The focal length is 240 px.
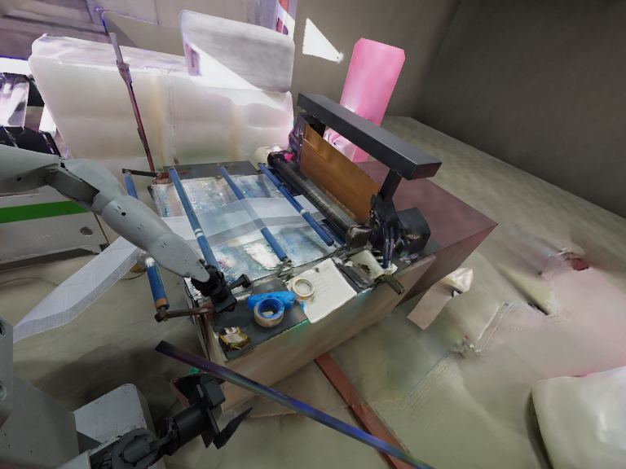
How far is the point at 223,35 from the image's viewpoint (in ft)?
4.520

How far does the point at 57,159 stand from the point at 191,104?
3.937 feet

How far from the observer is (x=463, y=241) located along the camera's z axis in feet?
5.744

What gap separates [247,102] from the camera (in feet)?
5.513

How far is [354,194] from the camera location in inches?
53.30

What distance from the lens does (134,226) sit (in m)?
0.633

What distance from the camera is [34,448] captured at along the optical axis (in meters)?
0.500

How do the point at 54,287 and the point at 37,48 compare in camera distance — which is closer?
the point at 37,48

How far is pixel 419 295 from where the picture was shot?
2.191 metres

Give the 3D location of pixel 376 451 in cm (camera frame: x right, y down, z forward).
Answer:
(34.0, 116.8, 127.1)

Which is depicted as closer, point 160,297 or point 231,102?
point 160,297

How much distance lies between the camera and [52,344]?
1319 mm

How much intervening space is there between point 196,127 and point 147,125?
28.1cm

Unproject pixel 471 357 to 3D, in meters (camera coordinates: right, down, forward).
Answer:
(1.220, 0.950, 1.818)

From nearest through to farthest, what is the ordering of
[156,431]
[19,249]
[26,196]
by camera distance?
[156,431], [26,196], [19,249]

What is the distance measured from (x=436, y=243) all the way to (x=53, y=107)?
2267 millimetres

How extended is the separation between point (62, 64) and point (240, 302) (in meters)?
1.485
